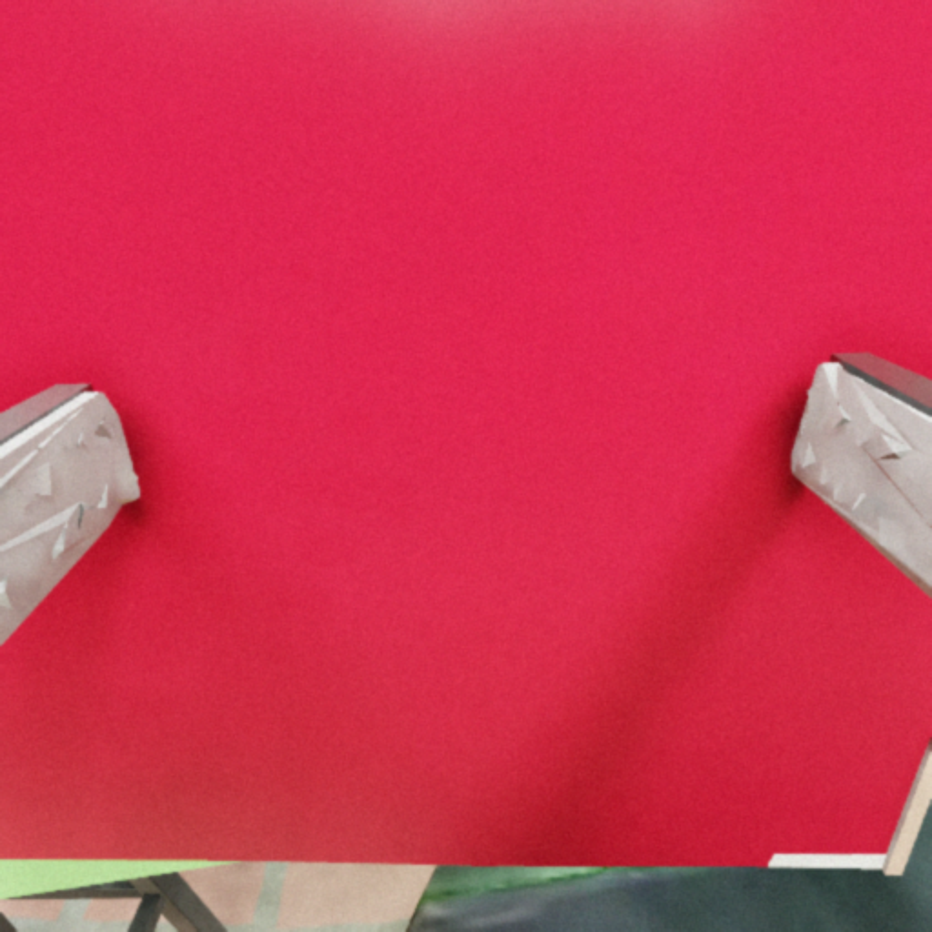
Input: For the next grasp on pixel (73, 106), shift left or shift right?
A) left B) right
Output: A) left
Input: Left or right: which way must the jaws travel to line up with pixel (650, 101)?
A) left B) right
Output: B) right
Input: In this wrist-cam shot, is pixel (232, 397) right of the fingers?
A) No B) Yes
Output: A) No
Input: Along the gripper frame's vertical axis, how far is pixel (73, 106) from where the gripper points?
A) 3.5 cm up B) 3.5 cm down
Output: A) 3.5 cm up
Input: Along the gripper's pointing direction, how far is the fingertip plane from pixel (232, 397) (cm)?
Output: 0.6 cm
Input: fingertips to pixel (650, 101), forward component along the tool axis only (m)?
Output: 0.010 m
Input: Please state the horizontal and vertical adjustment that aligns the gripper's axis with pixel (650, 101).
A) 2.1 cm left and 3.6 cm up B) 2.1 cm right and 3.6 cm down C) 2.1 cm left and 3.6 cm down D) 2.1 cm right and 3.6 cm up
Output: D) 2.1 cm right and 3.6 cm up
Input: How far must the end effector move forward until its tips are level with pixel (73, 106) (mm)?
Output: 10 mm
